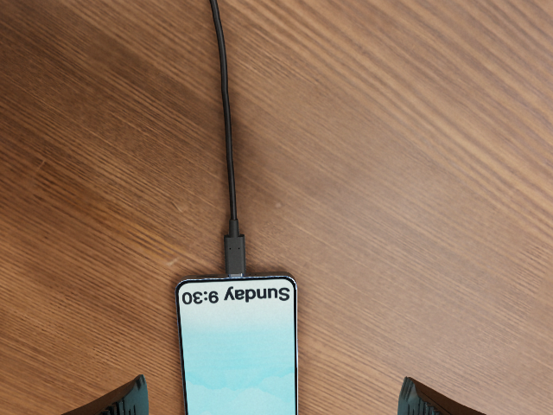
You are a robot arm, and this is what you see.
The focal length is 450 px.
[request] closest to cam between the point at (x=377, y=388) and the black charging cable at (x=225, y=105)?
[reply] The black charging cable at (x=225, y=105)
[request] How far away does the black charging plug at (x=231, y=256) sit from the point where this was shot?
[reply] 0.254 m
[request] please estimate depth for the point at (x=533, y=303)
[reply] 0.281 m
[request] What distance separates the point at (x=169, y=319) from the camera?
[reply] 0.270 m
[request] Could you estimate how far the point at (x=270, y=261) is from the camera?
[reply] 0.264 m
[request] What's the camera's distance to the point at (x=538, y=48)?
[reply] 0.242 m
